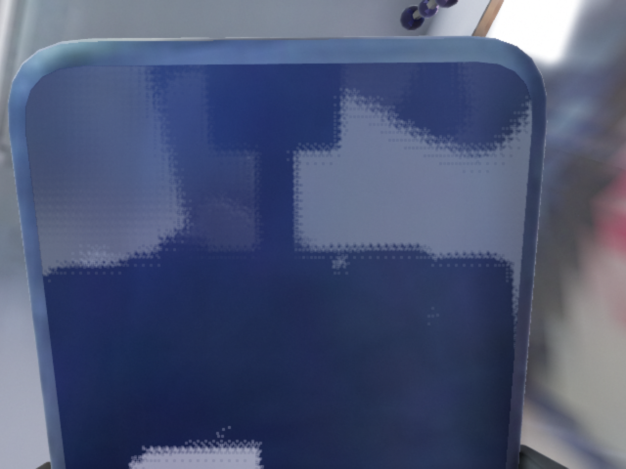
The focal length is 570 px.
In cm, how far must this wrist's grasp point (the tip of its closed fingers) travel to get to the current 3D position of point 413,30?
11.6

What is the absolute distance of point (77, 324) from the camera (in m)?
0.090

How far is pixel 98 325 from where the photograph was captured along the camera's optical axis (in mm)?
90

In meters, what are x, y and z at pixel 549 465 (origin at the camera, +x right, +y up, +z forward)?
(0.039, -0.038, 0.096)

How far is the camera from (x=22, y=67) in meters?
0.082

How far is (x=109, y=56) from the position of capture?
0.081 m

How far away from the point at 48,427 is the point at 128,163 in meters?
0.047

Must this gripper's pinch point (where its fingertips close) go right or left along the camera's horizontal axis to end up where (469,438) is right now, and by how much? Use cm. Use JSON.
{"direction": "right", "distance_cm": 3.1}

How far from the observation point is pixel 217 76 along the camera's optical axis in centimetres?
8.3

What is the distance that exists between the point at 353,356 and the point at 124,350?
0.121 feet

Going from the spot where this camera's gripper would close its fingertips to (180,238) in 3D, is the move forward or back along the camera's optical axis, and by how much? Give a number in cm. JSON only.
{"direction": "back", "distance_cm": 2.0}

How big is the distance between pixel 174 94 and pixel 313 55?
21mm

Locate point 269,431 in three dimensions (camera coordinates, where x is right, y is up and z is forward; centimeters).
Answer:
(-0.7, -3.3, 9.6)

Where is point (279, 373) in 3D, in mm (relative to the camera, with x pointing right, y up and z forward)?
(-6, -23, 94)

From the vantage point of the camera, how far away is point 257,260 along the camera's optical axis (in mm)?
90

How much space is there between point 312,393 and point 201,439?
20 millimetres

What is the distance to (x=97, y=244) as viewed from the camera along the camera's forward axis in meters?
0.087

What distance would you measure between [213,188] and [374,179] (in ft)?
0.080

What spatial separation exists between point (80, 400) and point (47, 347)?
0.010 meters

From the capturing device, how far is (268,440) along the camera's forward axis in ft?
0.317

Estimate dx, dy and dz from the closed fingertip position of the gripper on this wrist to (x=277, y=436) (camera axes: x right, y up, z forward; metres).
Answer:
(-0.002, 0.012, -0.011)

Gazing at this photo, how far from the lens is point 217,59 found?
8.2 centimetres
